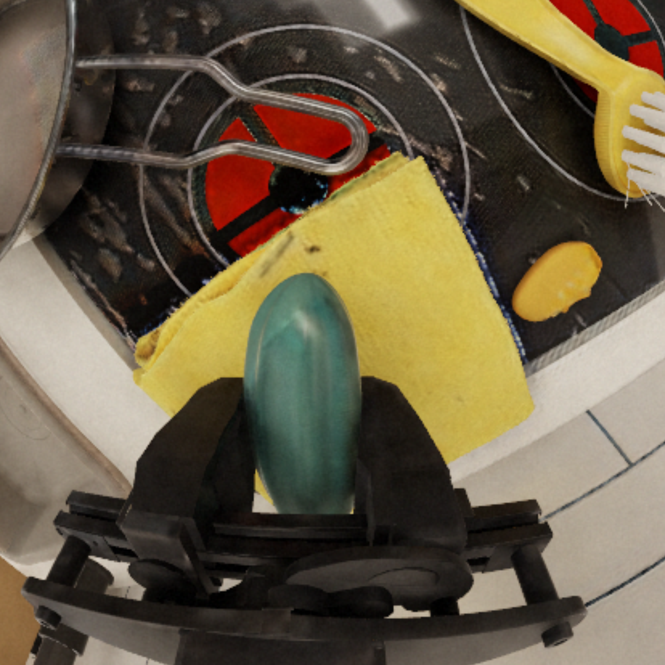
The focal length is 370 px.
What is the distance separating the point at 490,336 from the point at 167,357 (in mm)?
95

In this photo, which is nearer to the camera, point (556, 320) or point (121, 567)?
point (556, 320)

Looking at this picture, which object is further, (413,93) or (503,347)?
(503,347)

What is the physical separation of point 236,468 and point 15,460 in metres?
0.316

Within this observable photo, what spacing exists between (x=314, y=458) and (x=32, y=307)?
0.392 feet

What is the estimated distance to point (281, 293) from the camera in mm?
72

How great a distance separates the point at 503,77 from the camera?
7.9cm

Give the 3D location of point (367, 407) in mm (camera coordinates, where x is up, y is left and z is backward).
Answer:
(-16, -8, -80)

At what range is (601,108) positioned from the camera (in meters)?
0.068

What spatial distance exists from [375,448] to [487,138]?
8.5 centimetres

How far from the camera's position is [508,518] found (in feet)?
0.196

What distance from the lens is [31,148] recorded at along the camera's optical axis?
0.079 metres

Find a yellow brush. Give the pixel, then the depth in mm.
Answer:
[651,116], 59 mm

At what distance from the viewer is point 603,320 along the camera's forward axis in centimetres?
10.8

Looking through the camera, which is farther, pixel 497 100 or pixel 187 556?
pixel 497 100

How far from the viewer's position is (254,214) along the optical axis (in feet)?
0.313

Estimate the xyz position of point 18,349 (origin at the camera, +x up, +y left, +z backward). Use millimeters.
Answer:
(-4, 129, -115)

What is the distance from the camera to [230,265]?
97 mm
